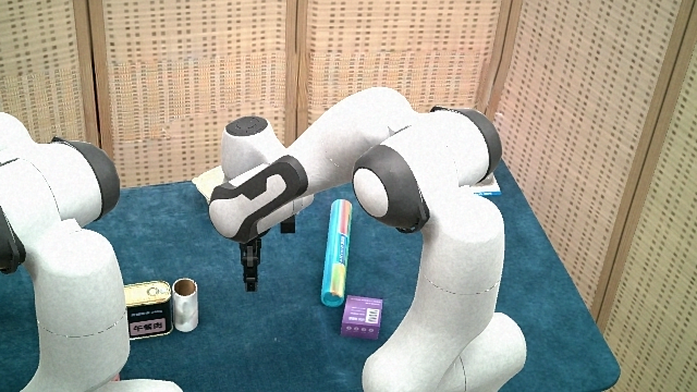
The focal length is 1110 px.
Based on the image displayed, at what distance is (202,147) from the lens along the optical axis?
9.279ft

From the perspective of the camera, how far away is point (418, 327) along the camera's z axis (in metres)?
1.52

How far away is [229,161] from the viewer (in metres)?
1.80

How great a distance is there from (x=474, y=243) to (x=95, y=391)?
53.7 cm

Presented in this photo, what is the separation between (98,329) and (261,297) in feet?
2.69

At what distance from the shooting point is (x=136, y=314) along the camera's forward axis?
6.602 ft

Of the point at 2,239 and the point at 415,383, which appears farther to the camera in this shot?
the point at 415,383

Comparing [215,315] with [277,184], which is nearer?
[277,184]

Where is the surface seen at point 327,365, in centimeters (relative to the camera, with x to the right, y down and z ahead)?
(-3.9, 31.1, 204.0)

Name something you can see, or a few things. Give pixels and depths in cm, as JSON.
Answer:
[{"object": "blue cylindrical package", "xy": [332, 289], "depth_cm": 212.6}, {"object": "small purple box", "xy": [357, 311], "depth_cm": 209.3}, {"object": "white cardboard tube", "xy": [188, 295], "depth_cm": 201.9}]

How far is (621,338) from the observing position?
2756mm

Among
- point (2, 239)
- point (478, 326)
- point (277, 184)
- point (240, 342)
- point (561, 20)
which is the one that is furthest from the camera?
point (561, 20)

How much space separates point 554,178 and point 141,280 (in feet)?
3.66

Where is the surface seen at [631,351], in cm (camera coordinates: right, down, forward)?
(69.7, 38.3, 273.8)

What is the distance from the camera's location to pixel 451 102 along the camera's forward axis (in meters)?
2.85

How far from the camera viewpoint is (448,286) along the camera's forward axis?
1449mm

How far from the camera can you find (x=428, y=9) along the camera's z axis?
8.735 ft

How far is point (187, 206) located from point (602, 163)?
97.9 centimetres
